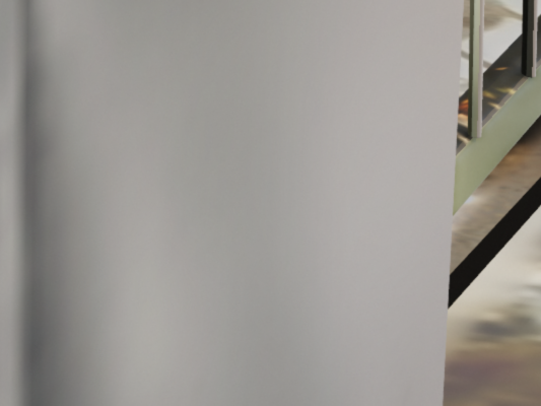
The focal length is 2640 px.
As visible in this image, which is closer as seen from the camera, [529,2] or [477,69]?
[477,69]

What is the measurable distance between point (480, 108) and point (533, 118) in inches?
4.87

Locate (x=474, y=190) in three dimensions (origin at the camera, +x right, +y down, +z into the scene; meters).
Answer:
(0.091, -0.006, 1.172)

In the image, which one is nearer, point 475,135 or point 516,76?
point 475,135

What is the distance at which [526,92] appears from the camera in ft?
4.12

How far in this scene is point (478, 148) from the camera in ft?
3.84

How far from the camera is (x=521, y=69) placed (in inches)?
49.65

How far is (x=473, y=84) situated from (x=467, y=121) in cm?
3.1

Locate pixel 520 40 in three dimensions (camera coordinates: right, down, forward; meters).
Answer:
(0.125, -0.082, 1.324)

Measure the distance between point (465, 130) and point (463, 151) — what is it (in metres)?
0.02

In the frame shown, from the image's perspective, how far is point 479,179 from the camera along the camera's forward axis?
1.18 meters

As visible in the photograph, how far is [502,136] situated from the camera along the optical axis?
1.22 m

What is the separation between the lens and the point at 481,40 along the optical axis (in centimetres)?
114.7

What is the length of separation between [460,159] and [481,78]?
0.04 meters

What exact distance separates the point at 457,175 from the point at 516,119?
0.11m

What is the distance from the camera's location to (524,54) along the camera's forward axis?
1.25 metres

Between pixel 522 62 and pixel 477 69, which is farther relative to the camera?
pixel 522 62

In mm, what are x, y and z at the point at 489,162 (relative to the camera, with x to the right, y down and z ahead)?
(99, -18, 1194)

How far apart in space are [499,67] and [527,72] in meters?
0.02

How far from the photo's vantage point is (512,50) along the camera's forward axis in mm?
1302

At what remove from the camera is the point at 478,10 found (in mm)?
1141
